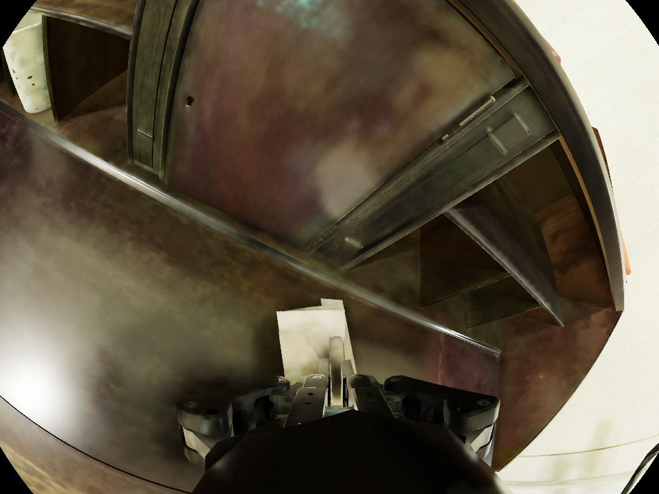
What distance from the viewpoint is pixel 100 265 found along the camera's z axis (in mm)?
155

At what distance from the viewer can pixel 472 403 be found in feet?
0.26

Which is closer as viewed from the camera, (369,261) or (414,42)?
(414,42)

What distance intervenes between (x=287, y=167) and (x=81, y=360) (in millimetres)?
211

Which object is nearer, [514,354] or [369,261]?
[369,261]

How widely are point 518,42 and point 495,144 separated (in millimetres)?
63

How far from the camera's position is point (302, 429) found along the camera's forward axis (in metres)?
0.04

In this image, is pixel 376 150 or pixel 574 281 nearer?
pixel 376 150

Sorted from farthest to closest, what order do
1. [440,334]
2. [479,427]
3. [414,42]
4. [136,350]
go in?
[440,334] → [136,350] → [414,42] → [479,427]

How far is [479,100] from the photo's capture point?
108 millimetres

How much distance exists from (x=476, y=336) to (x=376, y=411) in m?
0.37

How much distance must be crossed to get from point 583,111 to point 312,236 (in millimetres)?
226

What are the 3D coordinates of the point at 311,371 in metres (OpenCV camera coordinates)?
(-0.012, 0.086, 0.169)

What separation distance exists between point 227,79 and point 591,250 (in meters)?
0.55

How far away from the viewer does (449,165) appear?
5.72 inches

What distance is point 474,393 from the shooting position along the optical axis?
0.09m

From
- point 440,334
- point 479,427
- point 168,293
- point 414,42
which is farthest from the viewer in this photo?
point 440,334

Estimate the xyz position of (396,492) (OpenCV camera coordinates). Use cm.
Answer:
(0.8, 2.9, 2.1)

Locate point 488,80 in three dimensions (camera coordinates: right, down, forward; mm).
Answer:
(79, -83, 97)

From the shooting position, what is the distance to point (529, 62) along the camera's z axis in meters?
0.07

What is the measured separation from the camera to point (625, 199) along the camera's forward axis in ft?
1.14

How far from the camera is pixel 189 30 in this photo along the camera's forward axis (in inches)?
3.80

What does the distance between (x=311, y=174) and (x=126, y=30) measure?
0.545ft
